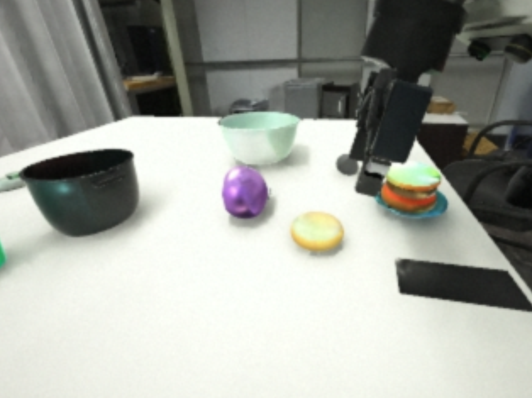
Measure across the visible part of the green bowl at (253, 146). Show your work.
Real size ≈ 13.4 cm
Opposite edges: (224, 138), (294, 138)
Size in the image = 294 - 224 = 70 px
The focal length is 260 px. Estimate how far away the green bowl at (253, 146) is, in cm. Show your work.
Distance = focal length · real size / size in the image = 260 · 13.4 / 70 = 49.8 cm
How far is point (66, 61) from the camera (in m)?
1.033
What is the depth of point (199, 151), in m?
0.602
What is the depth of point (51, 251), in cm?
30.5
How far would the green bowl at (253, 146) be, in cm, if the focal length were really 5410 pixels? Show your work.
Distance = focal length · real size / size in the image = 5410 · 13.4 / 70 = 1035.6 cm
